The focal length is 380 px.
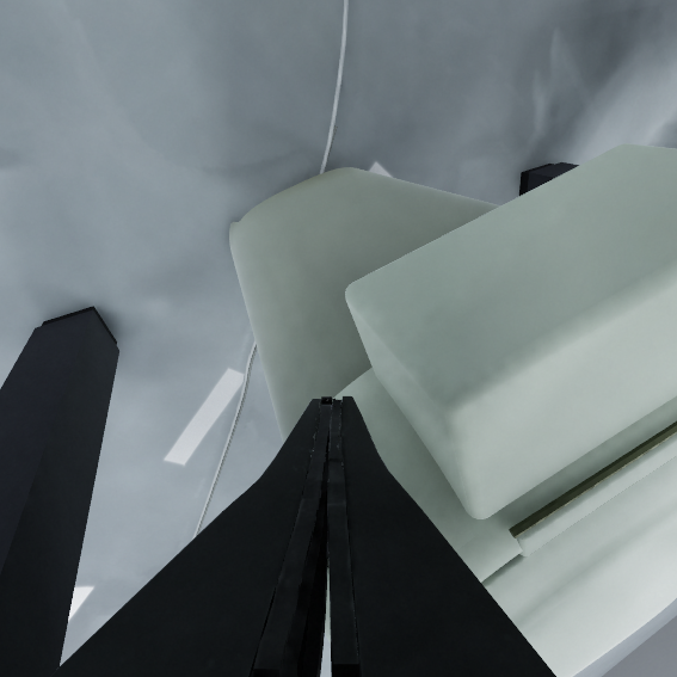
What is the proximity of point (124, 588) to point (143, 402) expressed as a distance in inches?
15.83

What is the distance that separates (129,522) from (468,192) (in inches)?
27.52

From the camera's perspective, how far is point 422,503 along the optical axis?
10.1cm

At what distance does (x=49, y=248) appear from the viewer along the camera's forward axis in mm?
376

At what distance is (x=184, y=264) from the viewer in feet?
1.407

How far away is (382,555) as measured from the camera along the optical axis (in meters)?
0.046

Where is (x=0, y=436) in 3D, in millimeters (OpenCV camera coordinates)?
(-231, 66, 268)

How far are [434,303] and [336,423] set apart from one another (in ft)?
0.116

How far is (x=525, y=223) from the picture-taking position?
100 mm

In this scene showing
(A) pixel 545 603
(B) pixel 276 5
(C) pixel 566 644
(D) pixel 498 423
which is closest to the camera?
(D) pixel 498 423

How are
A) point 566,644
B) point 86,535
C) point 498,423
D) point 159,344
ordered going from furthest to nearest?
point 86,535, point 159,344, point 566,644, point 498,423

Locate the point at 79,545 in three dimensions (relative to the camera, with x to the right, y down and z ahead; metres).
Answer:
(-0.165, 0.131, 0.251)

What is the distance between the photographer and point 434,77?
0.417 meters

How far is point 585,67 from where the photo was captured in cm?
47.5

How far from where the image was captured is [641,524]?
117mm

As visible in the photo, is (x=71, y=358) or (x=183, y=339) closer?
(x=71, y=358)

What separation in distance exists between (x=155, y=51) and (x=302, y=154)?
0.507 feet

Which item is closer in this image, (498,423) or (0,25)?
(498,423)

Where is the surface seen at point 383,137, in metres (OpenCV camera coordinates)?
(0.053, -0.234, 0.433)

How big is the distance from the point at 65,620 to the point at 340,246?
0.851ft

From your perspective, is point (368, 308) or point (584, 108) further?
point (584, 108)

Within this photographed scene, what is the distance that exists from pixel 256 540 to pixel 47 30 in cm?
42.8

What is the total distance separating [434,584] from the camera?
42mm
